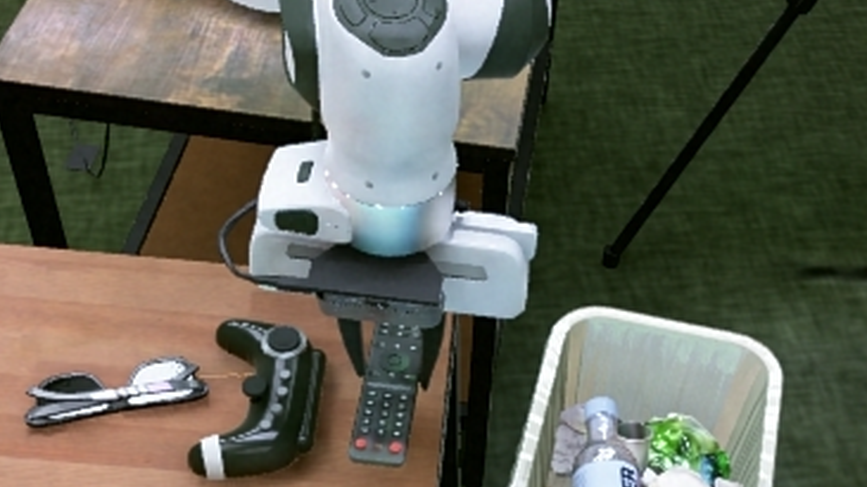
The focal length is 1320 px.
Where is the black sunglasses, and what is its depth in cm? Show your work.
Position in the image: (165, 386)
Opposite edges: (35, 403), (194, 376)
Size in pixels = √((194 − 35)² + (403 − 376)²) = 161 px
Actual size ≈ 12.9 cm
Distance = focal length × actual size / size in pixels = 1320 × 12.9 / 161 = 105.8 cm
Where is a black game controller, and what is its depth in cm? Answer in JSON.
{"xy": [293, 433], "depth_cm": 105.4}
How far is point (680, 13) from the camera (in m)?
2.33
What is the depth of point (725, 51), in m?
2.26
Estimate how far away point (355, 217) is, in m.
0.86
